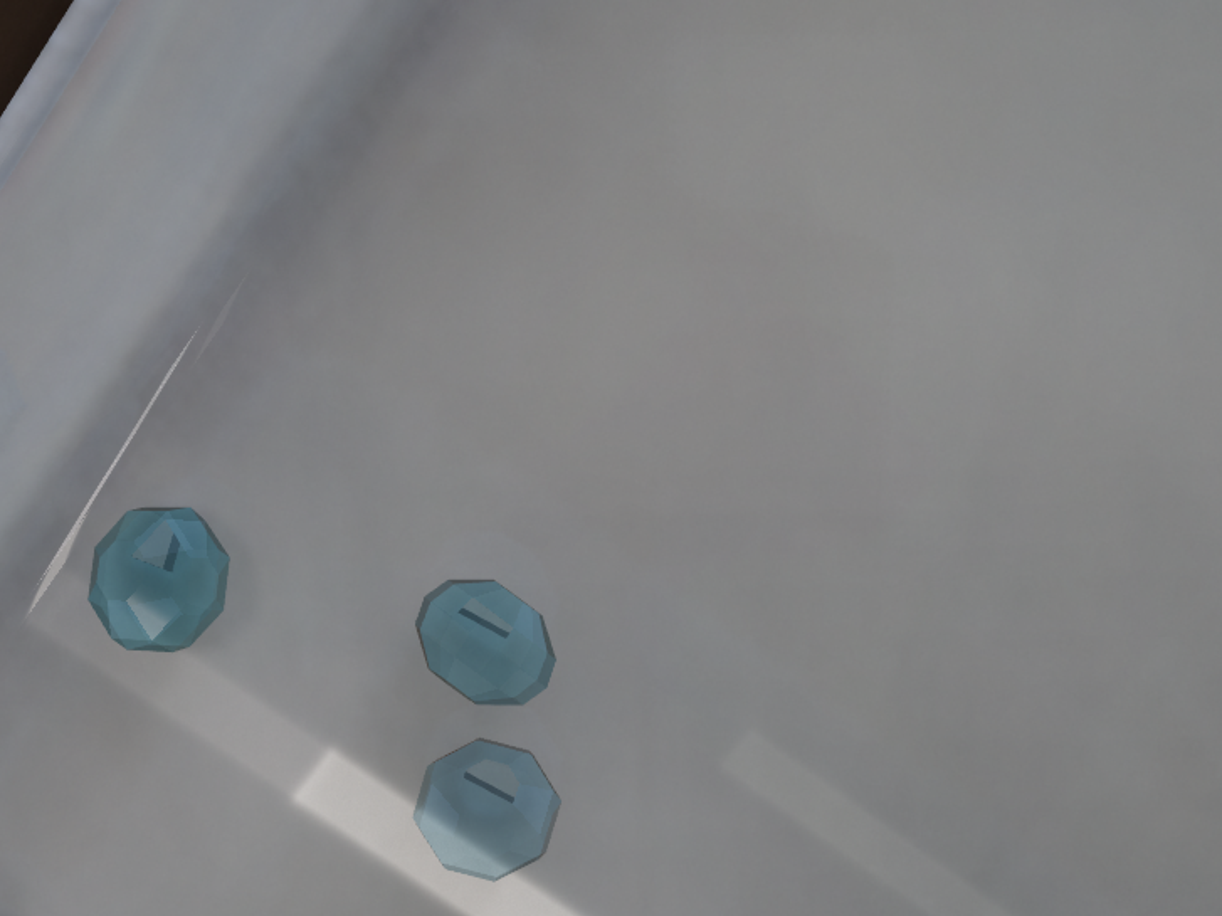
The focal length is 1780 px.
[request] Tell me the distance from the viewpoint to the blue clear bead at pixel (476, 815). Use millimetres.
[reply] Around 132 mm.
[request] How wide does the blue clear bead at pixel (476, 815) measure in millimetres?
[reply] Around 10 mm.
